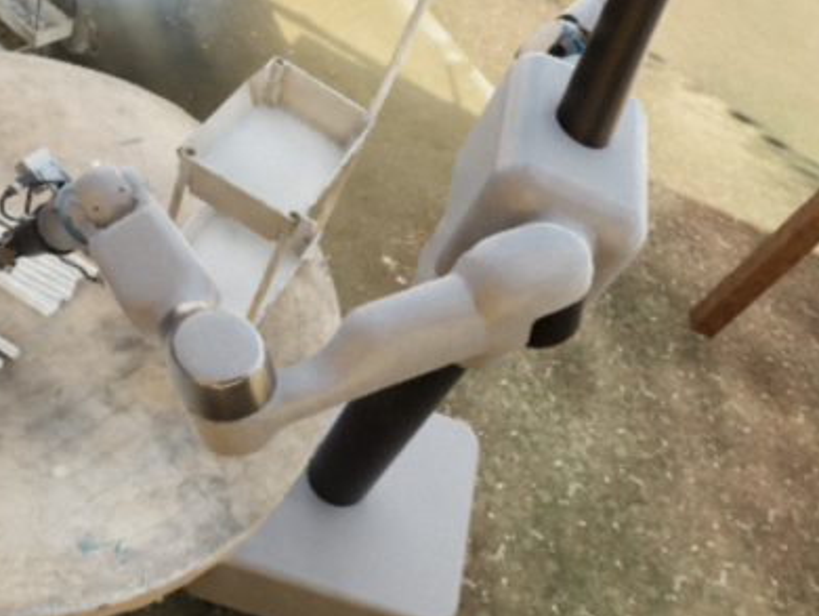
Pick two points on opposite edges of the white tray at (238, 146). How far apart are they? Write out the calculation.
Physical span ≈ 18.6 cm
Edge pixels: (218, 107), (326, 188)
Apparent span = √((326 − 218)² + (188 − 107)²) = 135 px
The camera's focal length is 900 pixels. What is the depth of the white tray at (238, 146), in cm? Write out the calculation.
Distance = focal length × physical span ÷ apparent span = 900 × 18.6 ÷ 135 = 124.0 cm
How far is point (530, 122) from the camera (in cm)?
101.7
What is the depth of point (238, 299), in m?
1.436
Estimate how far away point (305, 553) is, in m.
1.633
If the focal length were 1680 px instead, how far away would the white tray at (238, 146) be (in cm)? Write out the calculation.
Distance = focal length × physical span ÷ apparent span = 1680 × 18.6 ÷ 135 = 231.5 cm
